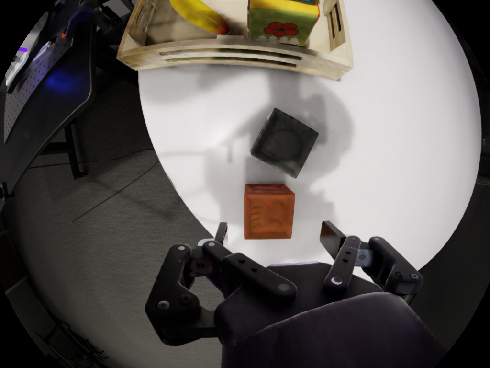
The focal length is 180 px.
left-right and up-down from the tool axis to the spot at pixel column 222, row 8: left 0.06 m, up 0.30 m
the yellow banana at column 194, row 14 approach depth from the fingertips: 0.05 m
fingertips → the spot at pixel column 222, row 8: 0.31 m
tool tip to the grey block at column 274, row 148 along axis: 0.02 m
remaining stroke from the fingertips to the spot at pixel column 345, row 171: 0.08 m
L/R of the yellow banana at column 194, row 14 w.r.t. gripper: left
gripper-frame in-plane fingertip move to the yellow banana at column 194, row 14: left 0.09 m, up 0.26 m
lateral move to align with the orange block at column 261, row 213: left 0.01 m
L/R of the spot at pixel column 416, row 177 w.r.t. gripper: right
